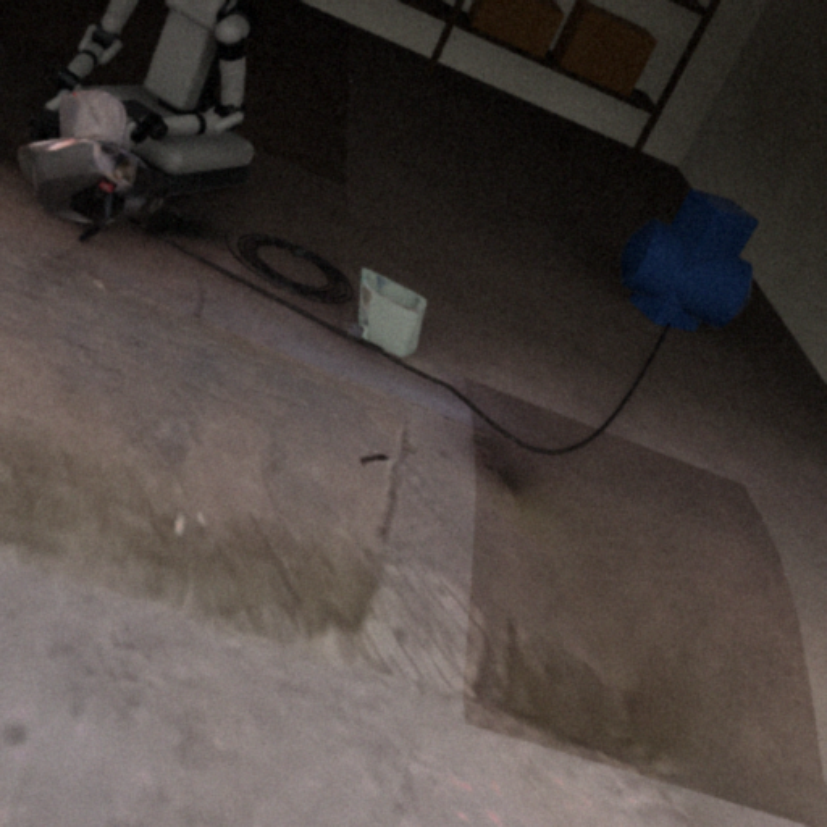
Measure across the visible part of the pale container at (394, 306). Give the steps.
Real size ≈ 20.5 cm
Edge pixels: (360, 302), (419, 329)
Size in the image = sqrt((419 - 360)^2 + (329 - 302)^2) = 65 px
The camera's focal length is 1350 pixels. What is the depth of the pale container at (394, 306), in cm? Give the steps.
Distance from the camera = focal length * real size / size in the image = 1350 * 20.5 / 65 = 425.8 cm
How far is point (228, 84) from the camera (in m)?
4.209
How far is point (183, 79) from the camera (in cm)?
430.6
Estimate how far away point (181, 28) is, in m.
4.264
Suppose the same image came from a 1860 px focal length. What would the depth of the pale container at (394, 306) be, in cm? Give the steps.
Distance from the camera = focal length * real size / size in the image = 1860 * 20.5 / 65 = 586.6 cm
